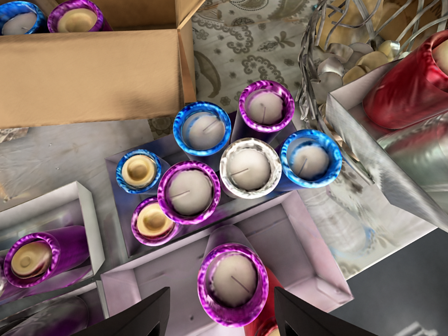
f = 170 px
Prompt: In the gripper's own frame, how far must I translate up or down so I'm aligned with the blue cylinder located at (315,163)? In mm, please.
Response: You'd move 74mm up.

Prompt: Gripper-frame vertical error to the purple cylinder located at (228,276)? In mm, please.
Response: Go 14mm down.

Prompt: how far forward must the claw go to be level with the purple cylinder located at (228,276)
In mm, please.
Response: 43mm in the pointing direction.

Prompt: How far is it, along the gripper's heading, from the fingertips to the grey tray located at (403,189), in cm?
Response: Roughly 2.7cm.

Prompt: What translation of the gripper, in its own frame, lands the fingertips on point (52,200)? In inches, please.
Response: Go 8.7in left, 1.1in up and 5.1in forward.

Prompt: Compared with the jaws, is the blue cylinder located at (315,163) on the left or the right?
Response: Easy: right.

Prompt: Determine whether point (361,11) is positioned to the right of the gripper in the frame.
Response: yes

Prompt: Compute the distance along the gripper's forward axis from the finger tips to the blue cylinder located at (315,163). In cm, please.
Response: 5.6cm along the approach axis.

